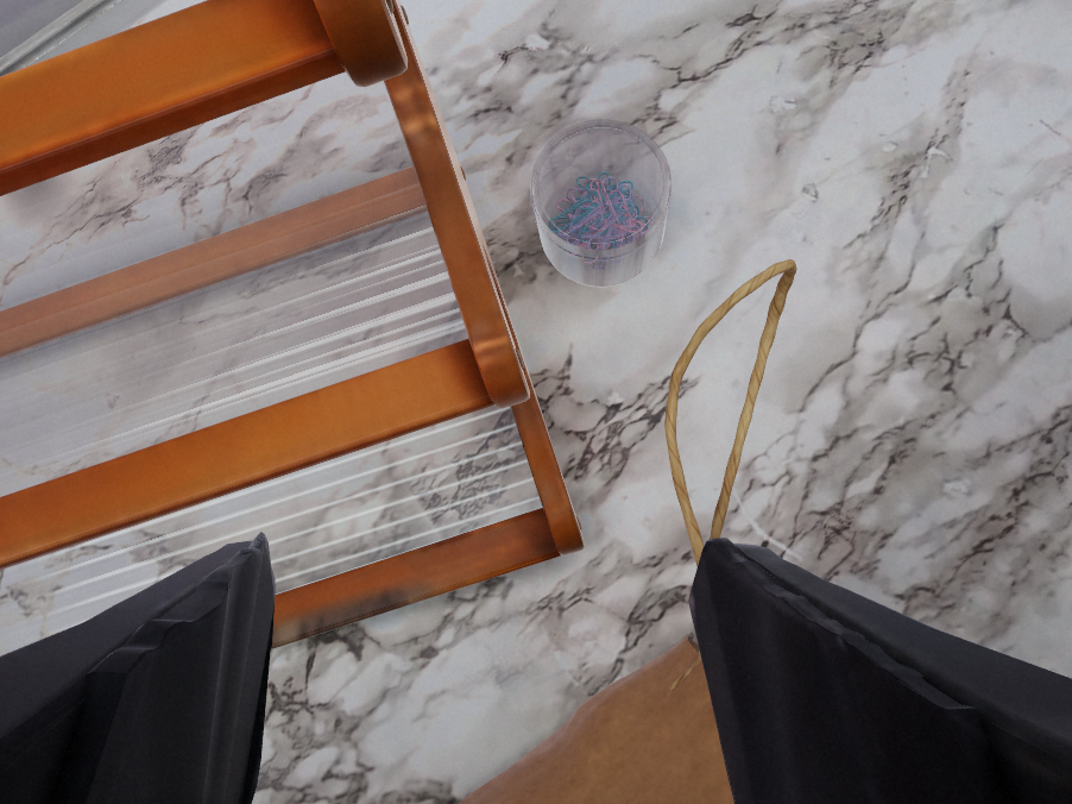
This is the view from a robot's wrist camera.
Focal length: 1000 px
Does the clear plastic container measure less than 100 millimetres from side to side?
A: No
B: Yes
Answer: B: Yes
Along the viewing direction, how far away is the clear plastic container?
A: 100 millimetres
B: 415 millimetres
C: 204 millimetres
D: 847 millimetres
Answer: B: 415 millimetres
